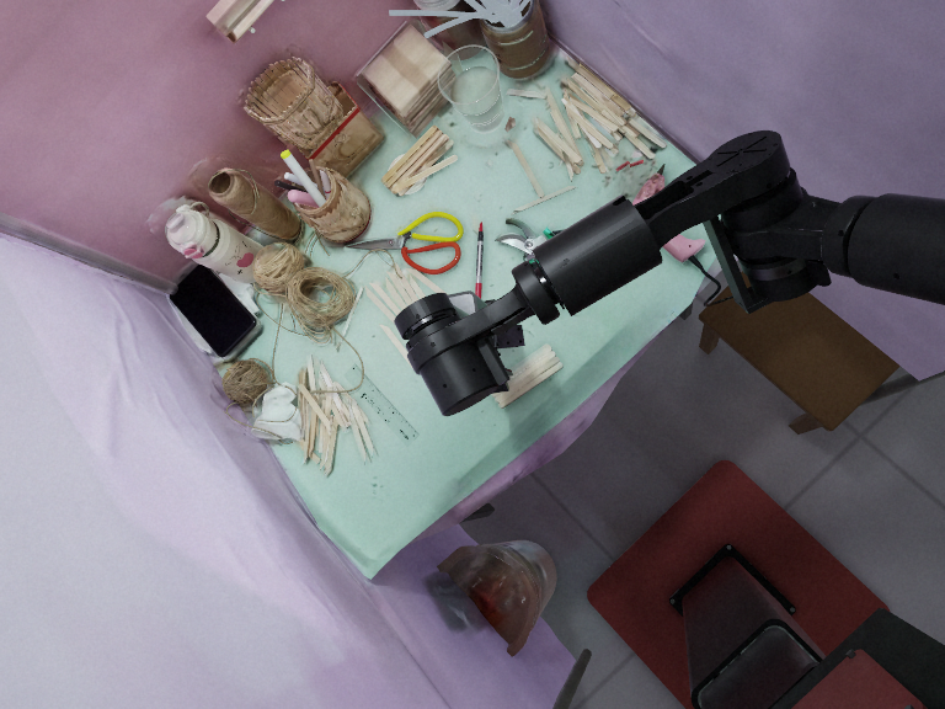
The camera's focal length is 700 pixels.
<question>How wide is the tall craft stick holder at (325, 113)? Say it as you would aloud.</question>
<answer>thirteen centimetres</answer>
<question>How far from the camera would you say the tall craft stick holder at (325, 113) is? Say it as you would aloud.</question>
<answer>one hundred three centimetres</answer>
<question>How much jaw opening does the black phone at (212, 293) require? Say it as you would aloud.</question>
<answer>nine centimetres</answer>
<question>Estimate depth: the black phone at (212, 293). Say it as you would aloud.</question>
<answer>one hundred eighteen centimetres</answer>
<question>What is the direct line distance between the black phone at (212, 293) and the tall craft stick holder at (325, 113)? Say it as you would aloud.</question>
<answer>thirty-seven centimetres</answer>
